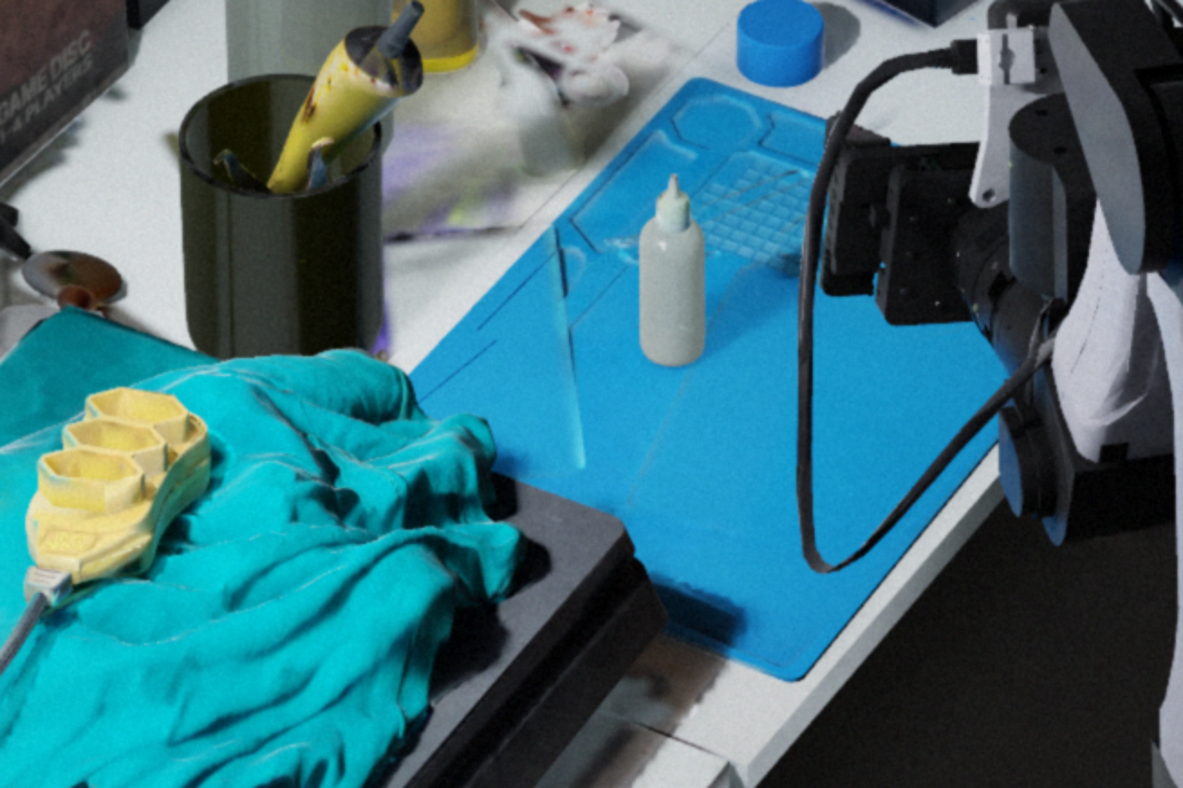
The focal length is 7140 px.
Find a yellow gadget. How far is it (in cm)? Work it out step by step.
Location: (107, 510)
Edge pixels: (41, 456), (158, 540)
Size in the image = √((158 − 41)² + (540 − 456)²) = 144 px
True size ≈ 5.3 cm
Depth = focal length × true size ÷ size in the image = 7140 × 5.3 ÷ 144 = 262.8 cm
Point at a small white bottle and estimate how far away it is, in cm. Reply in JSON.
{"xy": [679, 286], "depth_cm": 288.6}
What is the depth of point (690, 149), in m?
3.03
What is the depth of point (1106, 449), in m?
2.58
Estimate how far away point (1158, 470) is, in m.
2.59
